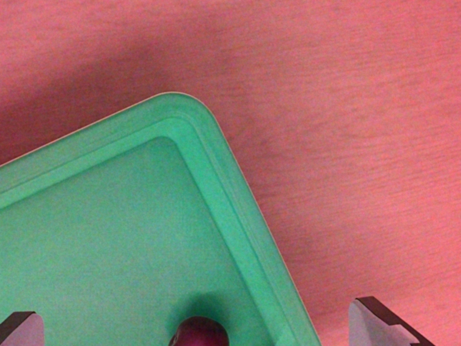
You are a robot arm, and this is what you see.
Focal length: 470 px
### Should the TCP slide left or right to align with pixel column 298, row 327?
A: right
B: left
A: right

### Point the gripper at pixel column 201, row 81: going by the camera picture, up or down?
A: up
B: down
A: up

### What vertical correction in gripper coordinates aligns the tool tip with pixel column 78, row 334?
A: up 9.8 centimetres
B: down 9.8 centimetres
B: down 9.8 centimetres

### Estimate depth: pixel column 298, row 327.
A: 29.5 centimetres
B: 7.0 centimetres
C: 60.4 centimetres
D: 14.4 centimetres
A: 29.5 centimetres

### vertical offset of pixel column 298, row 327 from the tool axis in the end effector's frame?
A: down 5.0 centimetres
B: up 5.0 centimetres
A: down 5.0 centimetres

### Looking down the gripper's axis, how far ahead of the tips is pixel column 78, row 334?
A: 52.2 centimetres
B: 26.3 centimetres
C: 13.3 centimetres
B: 26.3 centimetres

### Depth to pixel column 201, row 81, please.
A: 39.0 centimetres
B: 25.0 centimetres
A: 39.0 centimetres

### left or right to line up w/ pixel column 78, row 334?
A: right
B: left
B: left

